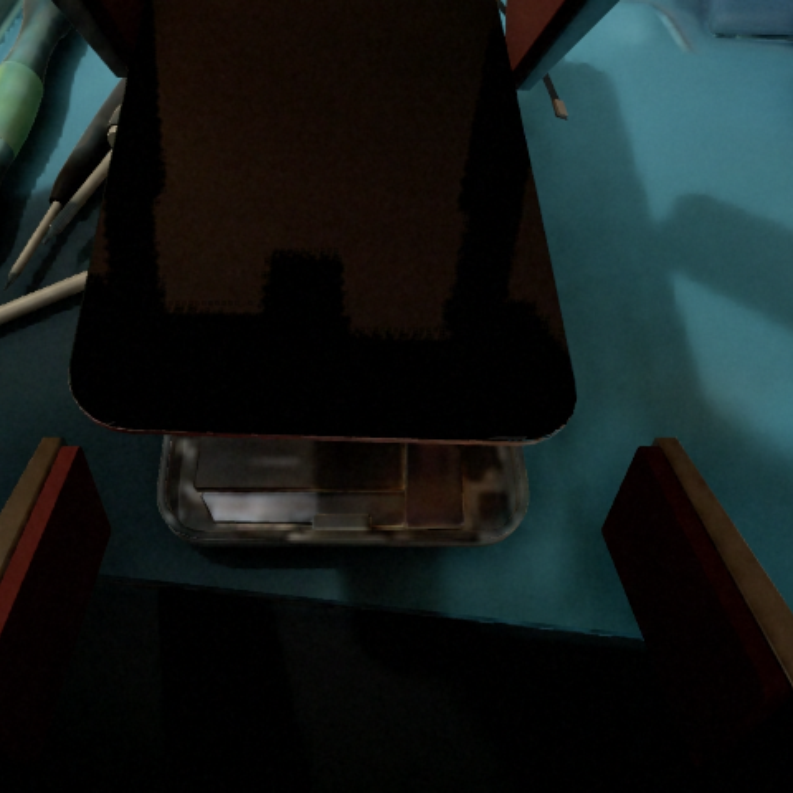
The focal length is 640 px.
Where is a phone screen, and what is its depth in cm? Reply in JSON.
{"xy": [370, 220], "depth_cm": 11.1}
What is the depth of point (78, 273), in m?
0.170
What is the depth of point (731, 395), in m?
0.152
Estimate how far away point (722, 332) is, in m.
0.160
